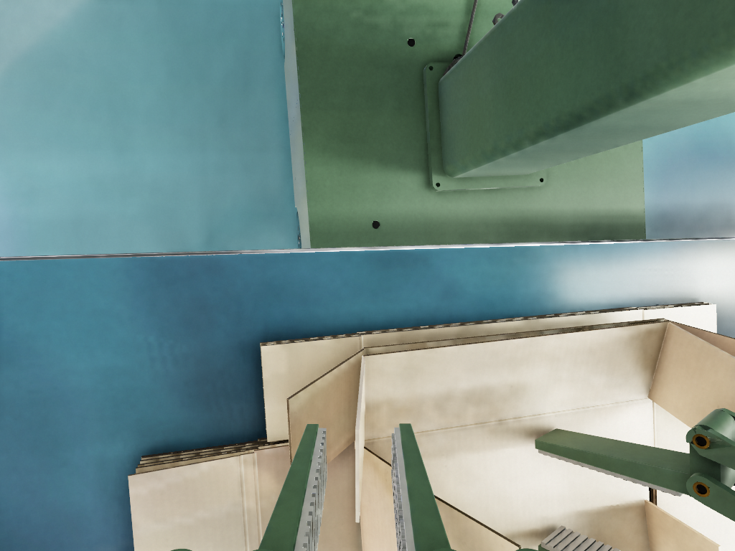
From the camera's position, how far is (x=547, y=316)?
0.285m

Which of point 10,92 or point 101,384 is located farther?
point 10,92

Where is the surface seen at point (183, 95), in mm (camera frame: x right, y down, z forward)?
(-352, -344, 945)

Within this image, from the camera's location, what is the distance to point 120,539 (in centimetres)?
24.8

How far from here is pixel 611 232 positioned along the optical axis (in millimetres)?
784

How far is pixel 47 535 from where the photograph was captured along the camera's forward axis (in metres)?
0.241

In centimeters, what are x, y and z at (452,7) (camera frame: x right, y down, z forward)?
(12.3, -38.8, 71.5)

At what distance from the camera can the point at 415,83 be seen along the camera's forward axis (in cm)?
70.9

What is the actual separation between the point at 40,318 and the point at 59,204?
2.639ft

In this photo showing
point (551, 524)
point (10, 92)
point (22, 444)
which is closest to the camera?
point (22, 444)

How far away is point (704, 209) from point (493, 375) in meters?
1.222

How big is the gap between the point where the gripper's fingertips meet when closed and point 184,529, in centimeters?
10.7

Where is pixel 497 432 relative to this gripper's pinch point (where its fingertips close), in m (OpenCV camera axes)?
(0.075, 0.016, 0.078)

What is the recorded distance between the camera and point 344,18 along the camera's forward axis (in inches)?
26.93

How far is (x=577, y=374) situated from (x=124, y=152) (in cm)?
91.8

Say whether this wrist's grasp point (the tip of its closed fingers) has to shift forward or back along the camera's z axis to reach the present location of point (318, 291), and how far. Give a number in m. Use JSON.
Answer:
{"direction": "forward", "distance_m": 0.070}

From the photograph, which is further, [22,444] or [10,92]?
[10,92]

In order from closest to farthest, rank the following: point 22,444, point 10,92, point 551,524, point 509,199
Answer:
1. point 22,444
2. point 551,524
3. point 509,199
4. point 10,92

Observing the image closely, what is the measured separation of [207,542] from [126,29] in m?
0.972

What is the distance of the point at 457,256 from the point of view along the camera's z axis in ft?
0.911

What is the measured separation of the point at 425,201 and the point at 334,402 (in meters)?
0.528

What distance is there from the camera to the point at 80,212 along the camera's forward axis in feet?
3.012

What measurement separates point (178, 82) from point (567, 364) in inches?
36.32

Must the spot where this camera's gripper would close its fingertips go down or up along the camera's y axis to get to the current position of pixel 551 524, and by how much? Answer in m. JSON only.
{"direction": "down", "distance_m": 0.071}

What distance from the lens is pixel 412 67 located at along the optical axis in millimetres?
707

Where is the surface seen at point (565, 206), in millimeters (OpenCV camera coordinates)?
(308, -107, 766)
